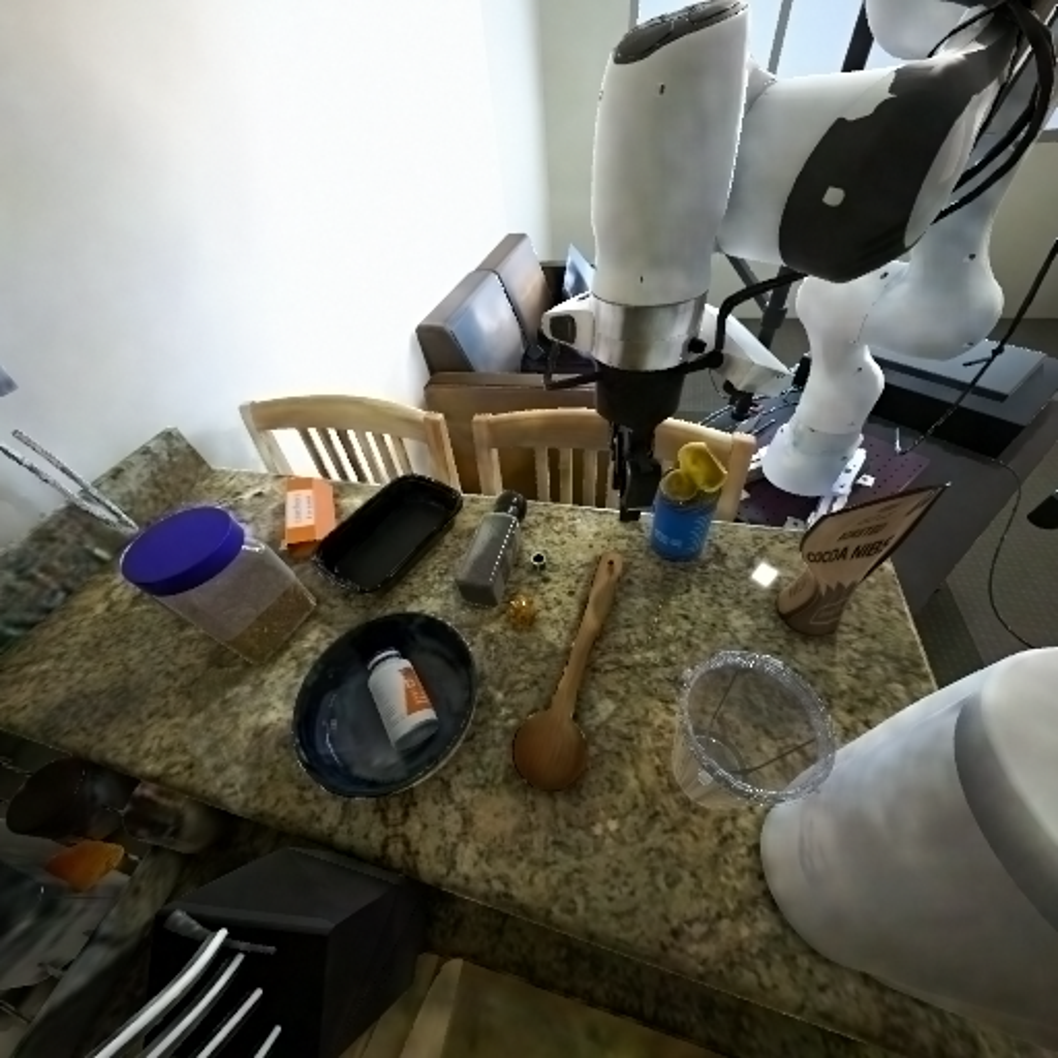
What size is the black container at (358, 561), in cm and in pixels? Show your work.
Real span: about 22.4 cm
Edge pixels: (337, 584), (440, 481)
Apparent span = sqrt((440 - 337)^2 + (584 - 481)^2) = 146 px
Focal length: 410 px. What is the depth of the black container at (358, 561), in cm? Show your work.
Depth = focal length * real span / apparent span = 410 * 22.4 / 146 = 62.9 cm
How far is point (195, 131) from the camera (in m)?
0.765
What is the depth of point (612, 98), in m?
0.229
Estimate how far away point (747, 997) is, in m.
0.316
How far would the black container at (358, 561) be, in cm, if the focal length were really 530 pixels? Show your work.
Depth = focal length * real span / apparent span = 530 * 22.4 / 146 = 81.3 cm
